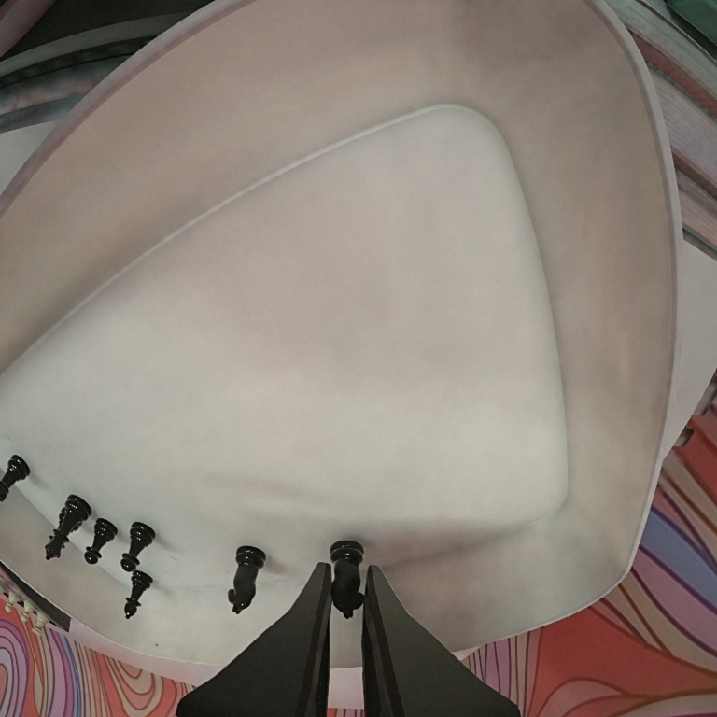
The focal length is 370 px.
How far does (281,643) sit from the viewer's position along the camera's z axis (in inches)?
2.49

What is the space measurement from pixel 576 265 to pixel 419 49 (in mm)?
53

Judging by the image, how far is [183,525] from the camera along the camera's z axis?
0.415 ft

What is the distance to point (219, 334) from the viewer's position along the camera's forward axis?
87 millimetres

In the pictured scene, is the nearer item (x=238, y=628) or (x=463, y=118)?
(x=463, y=118)

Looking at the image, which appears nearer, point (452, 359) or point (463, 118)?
point (463, 118)

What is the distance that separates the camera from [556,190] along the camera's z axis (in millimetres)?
61

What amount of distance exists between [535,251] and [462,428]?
53 mm

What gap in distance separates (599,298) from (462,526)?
0.317 ft

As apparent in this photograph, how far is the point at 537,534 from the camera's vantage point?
123mm

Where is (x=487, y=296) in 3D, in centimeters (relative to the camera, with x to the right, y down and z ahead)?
(3.1, -1.5, 8.2)

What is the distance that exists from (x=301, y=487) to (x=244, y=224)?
8.1 cm

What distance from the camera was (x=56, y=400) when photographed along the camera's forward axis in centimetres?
9.8

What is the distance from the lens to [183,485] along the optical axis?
0.114 metres

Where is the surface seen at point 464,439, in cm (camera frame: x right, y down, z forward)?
(3.1, 2.4, 10.3)

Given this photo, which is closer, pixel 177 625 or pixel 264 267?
pixel 264 267

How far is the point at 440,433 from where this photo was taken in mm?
101

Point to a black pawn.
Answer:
(138, 533)
